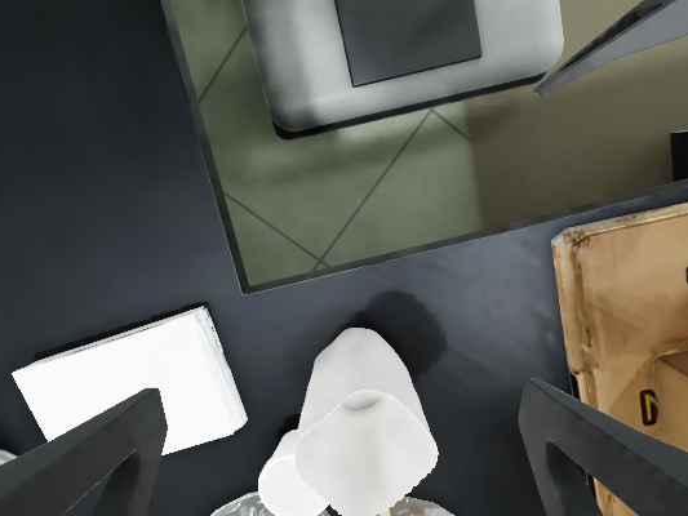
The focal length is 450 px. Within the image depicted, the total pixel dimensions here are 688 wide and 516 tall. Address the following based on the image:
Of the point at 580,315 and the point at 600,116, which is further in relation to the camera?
the point at 600,116

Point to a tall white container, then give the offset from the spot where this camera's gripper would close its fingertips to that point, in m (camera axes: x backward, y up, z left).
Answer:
(356, 410), offset (-0.238, -0.083, -0.010)

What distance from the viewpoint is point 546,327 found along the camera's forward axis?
0.340 metres

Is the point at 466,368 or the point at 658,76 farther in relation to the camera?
the point at 658,76

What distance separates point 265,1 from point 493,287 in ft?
1.843

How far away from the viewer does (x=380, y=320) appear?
338 mm

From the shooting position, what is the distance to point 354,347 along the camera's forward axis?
0.975ft

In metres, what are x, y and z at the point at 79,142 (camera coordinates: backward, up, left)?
(-0.310, 0.079, 0.181)

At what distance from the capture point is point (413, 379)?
13.69 inches

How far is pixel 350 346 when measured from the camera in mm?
301

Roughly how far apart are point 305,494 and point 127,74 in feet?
1.056

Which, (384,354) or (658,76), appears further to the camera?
(658,76)

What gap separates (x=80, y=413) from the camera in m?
0.329

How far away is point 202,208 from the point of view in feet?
1.050

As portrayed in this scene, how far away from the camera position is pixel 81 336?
0.339 metres

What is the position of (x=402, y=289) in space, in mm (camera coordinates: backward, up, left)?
(-333, -23, -43)

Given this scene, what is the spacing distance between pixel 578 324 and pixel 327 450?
20.3 cm

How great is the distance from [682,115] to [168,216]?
1.006 metres
